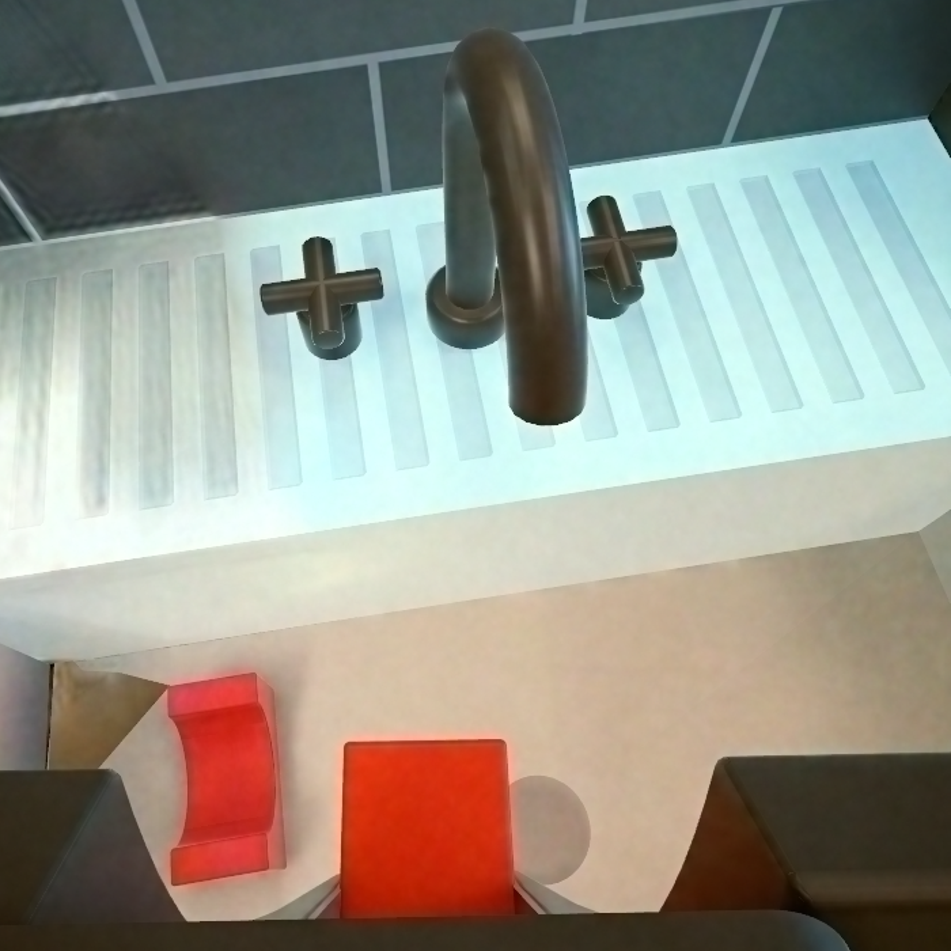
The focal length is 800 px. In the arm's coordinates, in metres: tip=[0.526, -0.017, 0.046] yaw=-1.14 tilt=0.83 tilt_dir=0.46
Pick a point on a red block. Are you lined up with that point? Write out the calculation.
Red block: pixel (246, 750)
Going straight down, the gripper lands at: (437, 871)
Gap right in the picture ≈ -0.063 m
Gap up in the picture ≈ 0.039 m
Picture right, in the arm's axes = (cos(yaw), sin(yaw)) = (cos(-1.14), sin(-1.14)) = (0.418, -0.909)
Picture up, in the arm's axes = (-sin(yaw), cos(yaw)) = (0.909, 0.418)
Move = gap right · picture right + gap up · picture up = -0.063 · (0.418, -0.909) + 0.039 · (0.909, 0.418) = (0.009, 0.074) m
Target = tip + move = (0.526, -0.017) + (0.009, 0.074) = (0.535, 0.057) m
Length of the move = √(0.009² + 0.074²) = 0.075 m
Lined up (within 0.02 m)? 0.075 ≥ 0.02, so no
